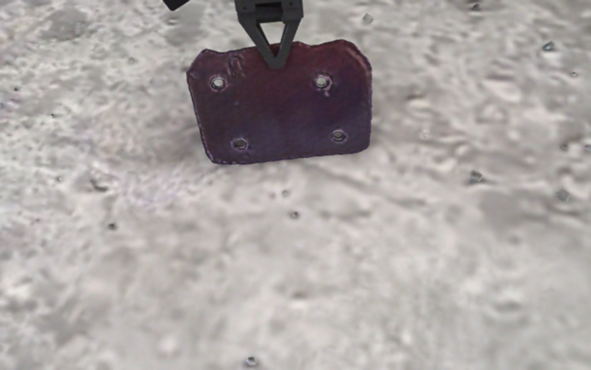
Judging by eye, point (104, 80) is 92.8 cm from the camera.
Between the dark maroon metal plate near (276, 105) and point (104, 80), the distance is 28.6 cm.
The distance from the camera to point (442, 4) comes out to 96.2 cm.
The real-world distance between point (13, 243) and point (107, 200) is approximately 11.7 cm.
Given point (395, 230) and point (461, 68), the farther one from the lens is point (461, 68).
A straight line from point (461, 68) to point (395, 230) would be 26.4 cm long.
The camera is separated from the dark maroon metal plate near (276, 105) by 78.2 cm.
In this image, the depth of point (107, 200) is roughly 81.6 cm.
